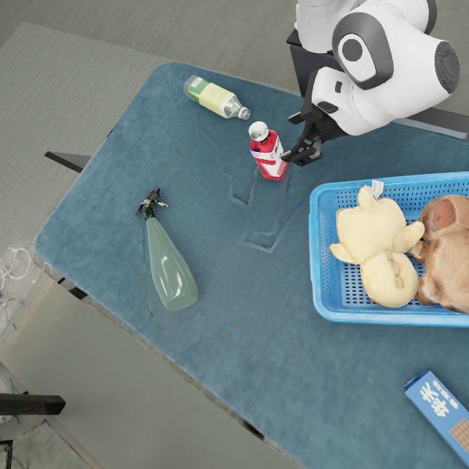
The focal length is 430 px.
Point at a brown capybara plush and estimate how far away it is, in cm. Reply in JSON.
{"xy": [465, 239], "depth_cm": 72.5}
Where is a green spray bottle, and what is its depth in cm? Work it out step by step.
Location: (165, 277)
Edge pixels: (151, 270), (181, 256)
Size in the image = √((181 − 151)² + (270 − 256)²) = 33 px
True size ≈ 7.3 cm
Distance from the camera = focal length × true size / size in the image = 430 × 7.3 / 33 = 95.1 cm
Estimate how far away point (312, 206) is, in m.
0.847
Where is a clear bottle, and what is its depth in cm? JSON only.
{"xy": [218, 94], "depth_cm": 112.4}
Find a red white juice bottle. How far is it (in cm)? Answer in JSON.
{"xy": [262, 157], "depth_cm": 92.8}
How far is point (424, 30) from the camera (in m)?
0.656
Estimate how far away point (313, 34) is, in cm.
109.6
